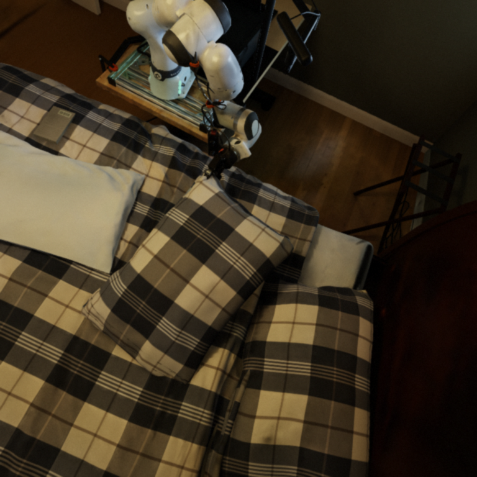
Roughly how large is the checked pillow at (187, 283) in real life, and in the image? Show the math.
Physical size ≈ 63.9 cm
Edge pixels: (127, 353), (249, 211)
Size in pixels = √((249 - 127)² + (353 - 211)²) = 187 px
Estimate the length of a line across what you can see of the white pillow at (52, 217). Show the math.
Physical size ≈ 39.5 cm
Edge pixels: (42, 252), (71, 158)
Size in pixels = √((71 - 42)² + (252 - 158)²) = 98 px
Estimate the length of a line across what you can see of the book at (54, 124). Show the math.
Physical size ≈ 11.1 cm
Edge pixels: (44, 118), (65, 131)
Size in pixels = √((65 - 44)² + (131 - 118)²) = 25 px
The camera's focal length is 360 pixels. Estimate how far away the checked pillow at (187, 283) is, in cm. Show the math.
Distance from the camera = focal length · physical size / size in pixels = 360 · 63.9 / 187 = 123.0 cm
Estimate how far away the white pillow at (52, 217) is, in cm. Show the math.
Distance from the camera = focal length · physical size / size in pixels = 360 · 39.5 / 98 = 145.1 cm
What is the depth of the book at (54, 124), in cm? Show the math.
Distance from the camera = focal length · physical size / size in pixels = 360 · 11.1 / 25 = 159.8 cm
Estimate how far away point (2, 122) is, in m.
1.555
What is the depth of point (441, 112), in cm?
242.2
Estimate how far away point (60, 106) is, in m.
1.635
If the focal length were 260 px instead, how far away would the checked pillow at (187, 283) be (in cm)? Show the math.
Distance from the camera = focal length · physical size / size in pixels = 260 · 63.9 / 187 = 88.8 cm
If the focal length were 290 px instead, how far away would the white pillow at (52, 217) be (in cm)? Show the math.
Distance from the camera = focal length · physical size / size in pixels = 290 · 39.5 / 98 = 116.9 cm
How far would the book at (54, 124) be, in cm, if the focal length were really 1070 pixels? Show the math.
Distance from the camera = focal length · physical size / size in pixels = 1070 · 11.1 / 25 = 475.1 cm
